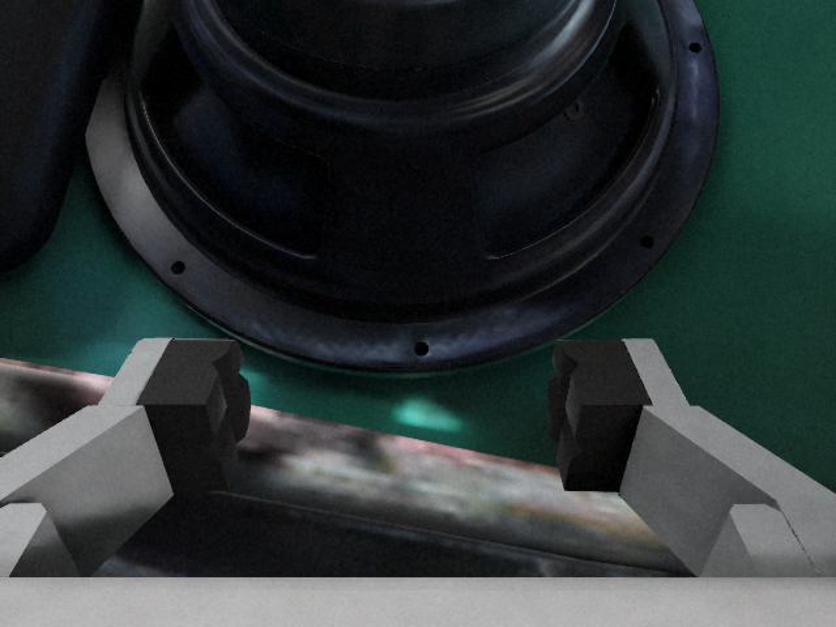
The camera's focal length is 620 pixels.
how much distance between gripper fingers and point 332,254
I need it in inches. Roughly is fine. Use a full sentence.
The Euclidean distance from the gripper fingertips to point 332,254 is 3 in.
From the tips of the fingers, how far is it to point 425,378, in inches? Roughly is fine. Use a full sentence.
The straight-line distance between the gripper tips and point 425,378 is 3 in.
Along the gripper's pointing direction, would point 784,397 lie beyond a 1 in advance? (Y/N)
Y
